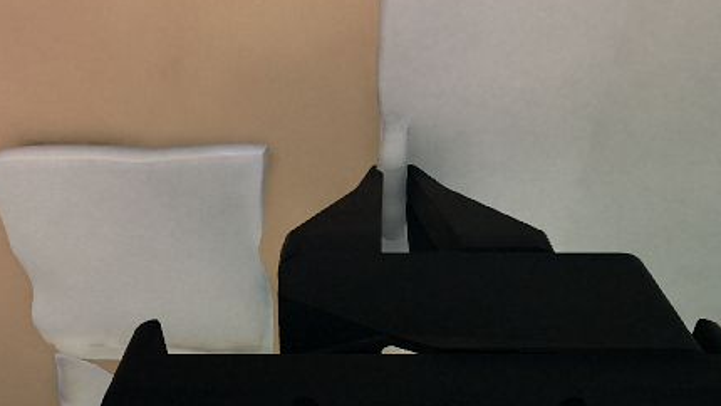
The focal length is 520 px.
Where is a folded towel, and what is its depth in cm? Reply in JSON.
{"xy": [113, 257], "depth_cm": 30.2}
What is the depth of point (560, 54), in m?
0.17
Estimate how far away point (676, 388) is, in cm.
7.6
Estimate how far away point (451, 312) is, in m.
0.09
